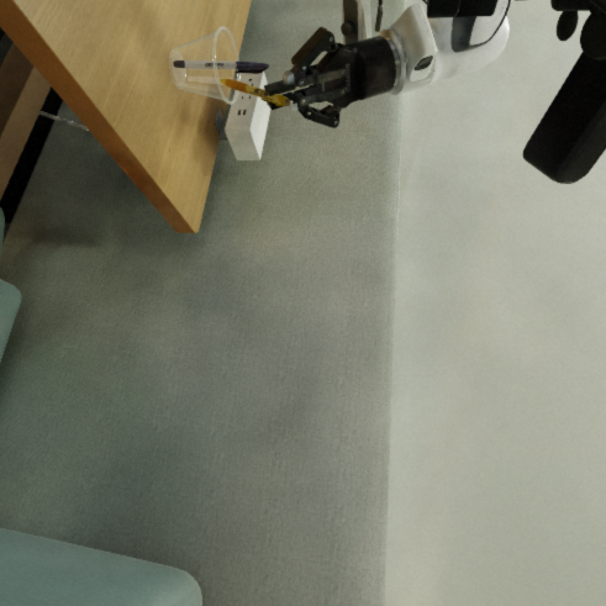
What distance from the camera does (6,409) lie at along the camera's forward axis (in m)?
0.76

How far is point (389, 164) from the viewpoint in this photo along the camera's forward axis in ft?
2.74

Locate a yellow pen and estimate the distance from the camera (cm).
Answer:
(243,85), 59.8 cm

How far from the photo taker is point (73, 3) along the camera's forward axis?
0.42 m

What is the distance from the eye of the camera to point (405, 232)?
2.804 feet

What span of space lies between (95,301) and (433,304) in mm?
599

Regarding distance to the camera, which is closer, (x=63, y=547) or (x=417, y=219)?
(x=63, y=547)

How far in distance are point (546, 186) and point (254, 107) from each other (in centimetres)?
57.1

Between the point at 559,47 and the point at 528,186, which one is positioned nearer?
the point at 528,186

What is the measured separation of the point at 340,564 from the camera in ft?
2.06

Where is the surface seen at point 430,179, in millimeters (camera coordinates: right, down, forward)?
(256, -249, 887)

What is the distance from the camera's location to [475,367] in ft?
2.48

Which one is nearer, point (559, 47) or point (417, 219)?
point (417, 219)

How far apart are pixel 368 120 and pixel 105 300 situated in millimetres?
604

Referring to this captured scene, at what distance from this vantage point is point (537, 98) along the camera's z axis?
3.021ft

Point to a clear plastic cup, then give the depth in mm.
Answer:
(185,66), 589 mm

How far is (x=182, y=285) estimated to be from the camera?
798 millimetres

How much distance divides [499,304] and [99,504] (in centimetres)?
71.1

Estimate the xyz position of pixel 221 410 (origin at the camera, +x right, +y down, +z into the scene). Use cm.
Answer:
(-12.6, 16.4, 71.6)
